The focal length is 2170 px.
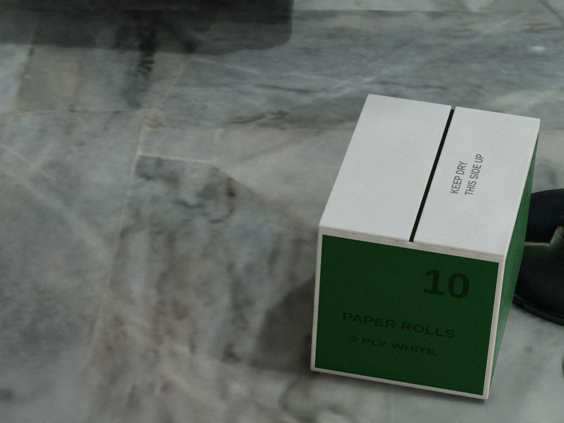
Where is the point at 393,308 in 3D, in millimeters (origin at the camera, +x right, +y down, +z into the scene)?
(116, 101, 2256)

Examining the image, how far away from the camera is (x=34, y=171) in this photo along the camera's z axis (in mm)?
2647

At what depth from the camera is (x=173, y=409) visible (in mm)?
2272

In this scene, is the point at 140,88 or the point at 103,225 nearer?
the point at 103,225

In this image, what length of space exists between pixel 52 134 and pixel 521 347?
2.263 feet

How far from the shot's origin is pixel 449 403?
2.300 metres

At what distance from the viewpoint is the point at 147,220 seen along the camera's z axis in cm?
256.8

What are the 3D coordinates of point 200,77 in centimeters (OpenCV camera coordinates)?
(-10.8, -17.6, 285.5)

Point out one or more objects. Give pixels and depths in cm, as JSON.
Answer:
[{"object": "carton", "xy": [467, 201], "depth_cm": 225.4}]

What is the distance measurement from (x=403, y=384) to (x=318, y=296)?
138mm

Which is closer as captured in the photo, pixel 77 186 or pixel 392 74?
pixel 77 186

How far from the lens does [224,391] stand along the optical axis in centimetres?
230.0

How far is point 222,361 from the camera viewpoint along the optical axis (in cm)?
234.5

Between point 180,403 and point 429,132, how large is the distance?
0.401 metres

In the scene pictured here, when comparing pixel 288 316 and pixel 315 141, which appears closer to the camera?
pixel 288 316

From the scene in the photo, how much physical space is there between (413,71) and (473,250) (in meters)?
0.743

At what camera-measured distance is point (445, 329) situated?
88.76 inches

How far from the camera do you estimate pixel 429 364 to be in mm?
2288
